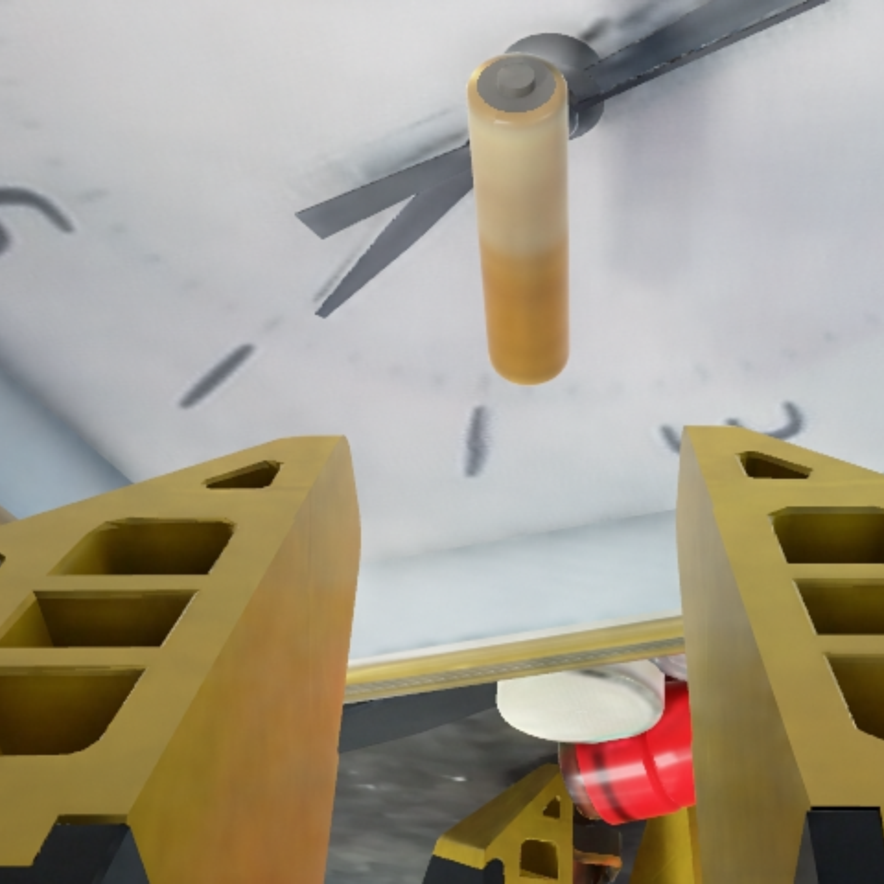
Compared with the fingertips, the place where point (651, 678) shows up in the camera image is lower.
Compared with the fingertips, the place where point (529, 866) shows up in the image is lower.
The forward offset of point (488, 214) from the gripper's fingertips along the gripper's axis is 3.8 cm.
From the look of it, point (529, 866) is 41.0 cm from the camera.
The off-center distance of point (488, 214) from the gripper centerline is 0.5 cm to the left.
